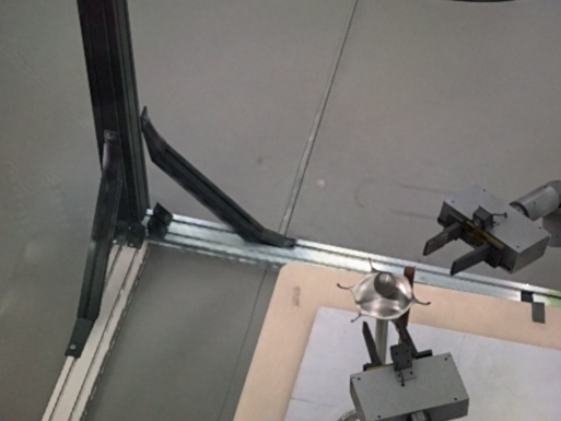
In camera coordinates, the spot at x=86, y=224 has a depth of 3.65 m.
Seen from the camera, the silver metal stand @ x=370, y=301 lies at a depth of 2.15 m.
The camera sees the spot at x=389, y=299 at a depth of 2.15 m.
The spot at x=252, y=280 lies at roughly 3.53 m from the camera.
